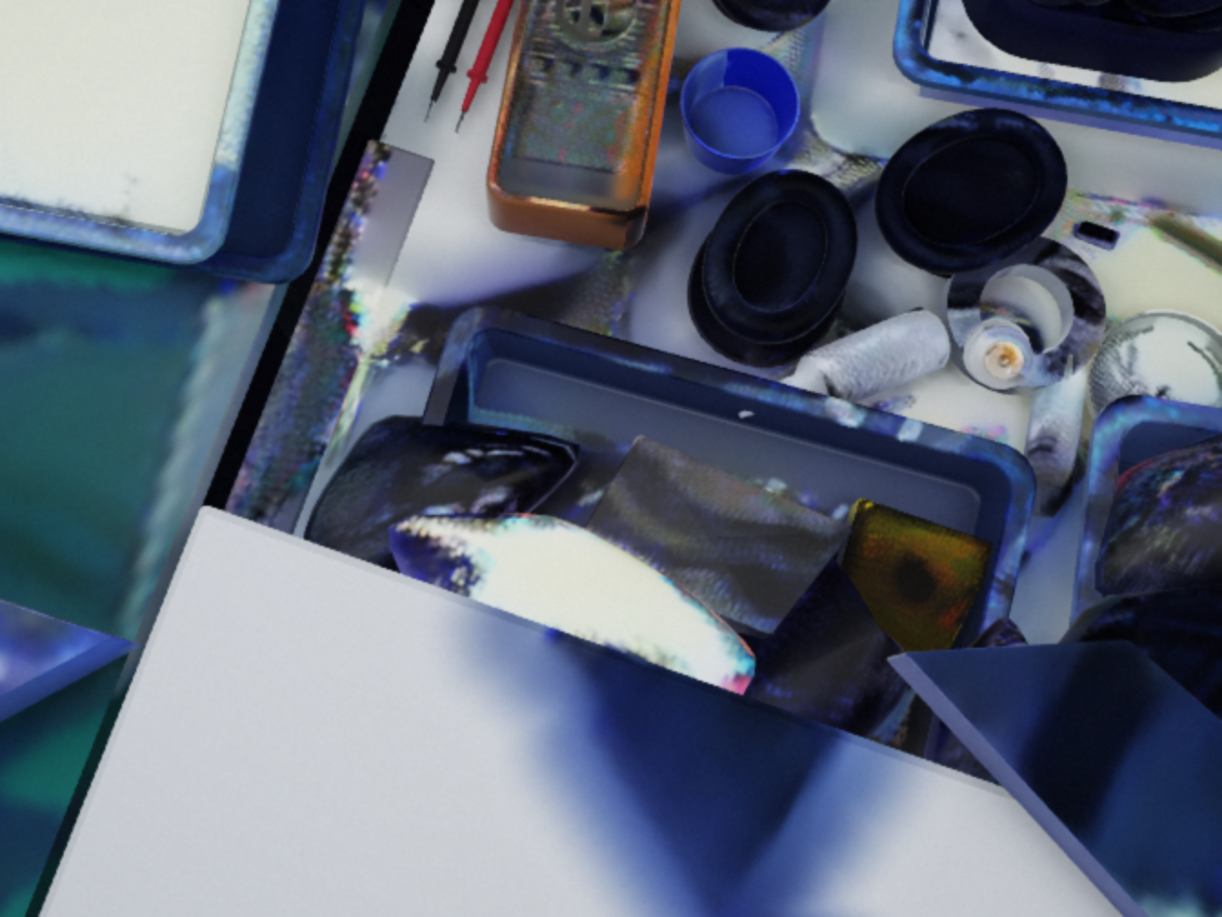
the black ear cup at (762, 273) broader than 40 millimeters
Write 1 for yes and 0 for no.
1
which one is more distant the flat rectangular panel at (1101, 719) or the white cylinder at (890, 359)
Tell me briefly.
the white cylinder
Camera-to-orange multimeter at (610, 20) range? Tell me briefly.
Depth: 922 millimeters.
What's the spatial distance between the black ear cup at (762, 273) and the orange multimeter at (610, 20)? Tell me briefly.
Around 163 millimeters.
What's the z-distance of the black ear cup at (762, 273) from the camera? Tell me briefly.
920 millimeters.
